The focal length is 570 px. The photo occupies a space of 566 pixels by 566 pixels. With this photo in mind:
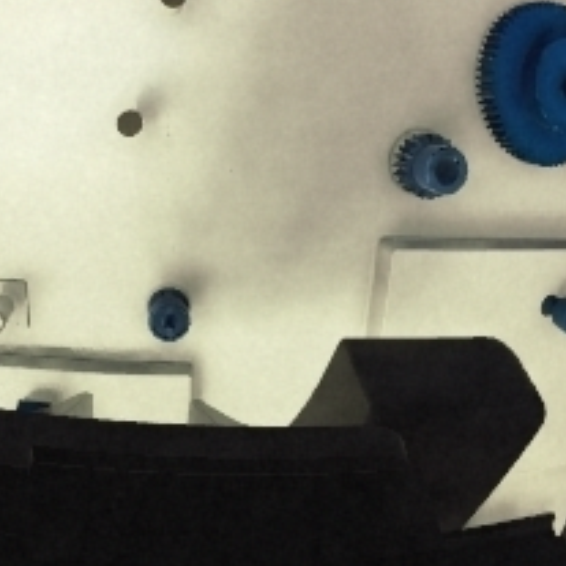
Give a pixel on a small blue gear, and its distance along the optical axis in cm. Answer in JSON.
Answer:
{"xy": [438, 173], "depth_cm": 18.9}

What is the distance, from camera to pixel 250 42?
0.169 m

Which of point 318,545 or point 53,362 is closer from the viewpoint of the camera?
point 318,545

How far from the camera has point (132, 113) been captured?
5.97 inches

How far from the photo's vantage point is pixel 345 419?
0.052 meters

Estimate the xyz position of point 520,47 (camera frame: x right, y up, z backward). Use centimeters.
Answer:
(8.8, 7.9, -18.0)

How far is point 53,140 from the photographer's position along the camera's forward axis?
165 mm

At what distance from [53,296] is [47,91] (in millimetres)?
69

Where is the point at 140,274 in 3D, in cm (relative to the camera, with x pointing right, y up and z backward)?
(-4.7, 0.2, -18.6)

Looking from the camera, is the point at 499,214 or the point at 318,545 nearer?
the point at 318,545

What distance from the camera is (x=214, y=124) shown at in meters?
0.175

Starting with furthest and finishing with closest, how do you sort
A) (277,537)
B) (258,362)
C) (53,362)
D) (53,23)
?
1. (258,362)
2. (53,362)
3. (53,23)
4. (277,537)

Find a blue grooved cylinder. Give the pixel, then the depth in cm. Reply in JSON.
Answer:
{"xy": [170, 321], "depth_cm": 17.6}

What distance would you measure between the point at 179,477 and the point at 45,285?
0.160 m

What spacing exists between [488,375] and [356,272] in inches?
5.97

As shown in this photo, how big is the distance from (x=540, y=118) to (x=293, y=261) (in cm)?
10.2

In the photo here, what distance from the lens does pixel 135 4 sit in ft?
0.515

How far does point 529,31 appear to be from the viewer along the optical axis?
0.179 m

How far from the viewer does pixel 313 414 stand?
2.37 inches
